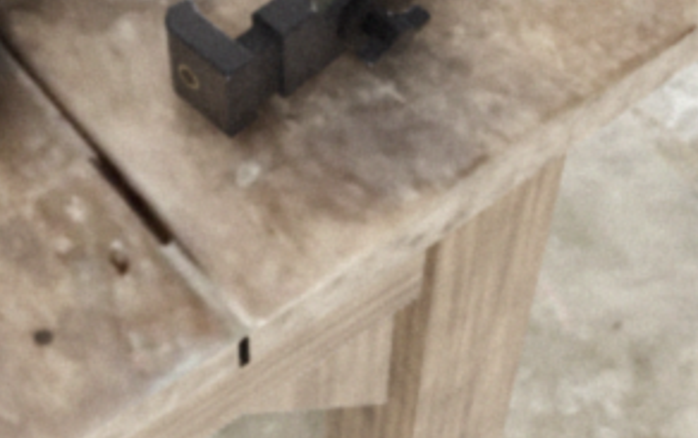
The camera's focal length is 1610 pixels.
the small black wing screw near x=388, y=37 → the surface at x=163, y=338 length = 4.5 in
estimated depth of the small black wing screw near x=388, y=37 = 19.3 in
the surface at x=137, y=197 z distance from camera = 19.0 in
camera proximity the surface at x=25, y=317 vs the surface at x=338, y=369 = the surface at x=25, y=317
the surface at x=589, y=15 observed depth = 20.4 in
